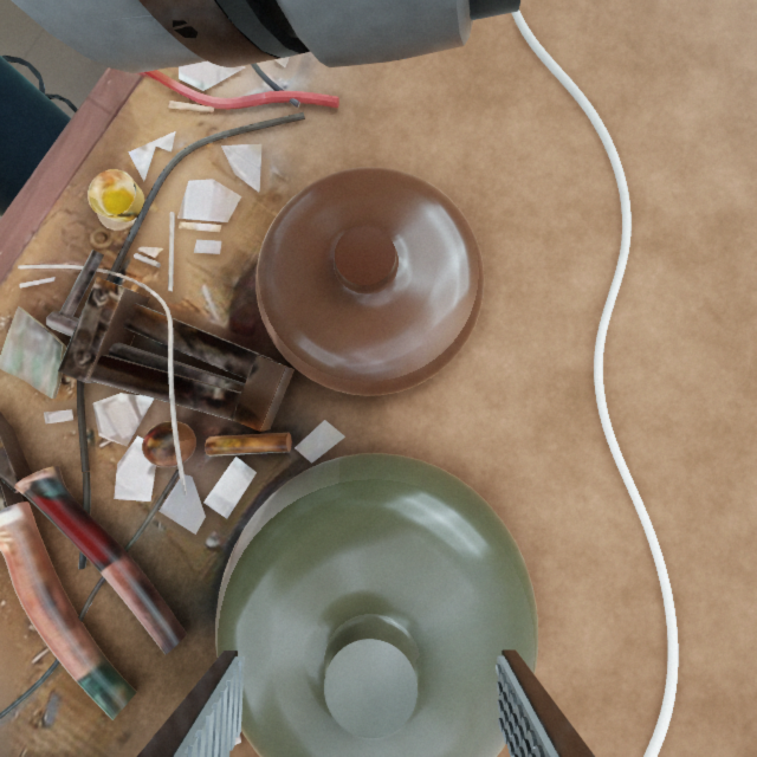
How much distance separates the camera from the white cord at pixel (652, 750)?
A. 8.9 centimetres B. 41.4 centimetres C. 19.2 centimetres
C
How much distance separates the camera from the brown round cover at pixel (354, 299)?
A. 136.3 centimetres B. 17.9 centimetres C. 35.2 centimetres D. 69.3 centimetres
B
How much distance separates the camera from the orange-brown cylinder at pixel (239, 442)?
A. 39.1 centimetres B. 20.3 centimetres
B
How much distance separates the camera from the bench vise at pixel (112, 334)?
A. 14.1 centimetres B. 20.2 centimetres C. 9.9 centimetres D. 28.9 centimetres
B
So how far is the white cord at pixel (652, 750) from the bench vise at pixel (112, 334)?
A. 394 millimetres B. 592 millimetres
A
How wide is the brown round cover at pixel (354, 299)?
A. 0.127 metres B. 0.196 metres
A
